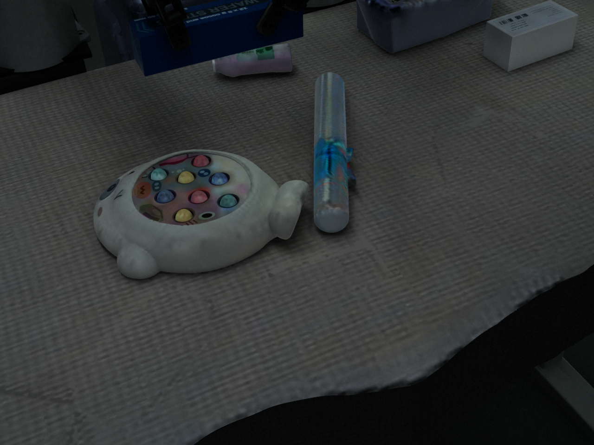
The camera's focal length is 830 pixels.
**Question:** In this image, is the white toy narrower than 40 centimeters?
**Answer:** Yes.

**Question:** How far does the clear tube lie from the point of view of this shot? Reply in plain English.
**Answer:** Along the camera's viewing axis, the clear tube is 95.5 centimeters out.

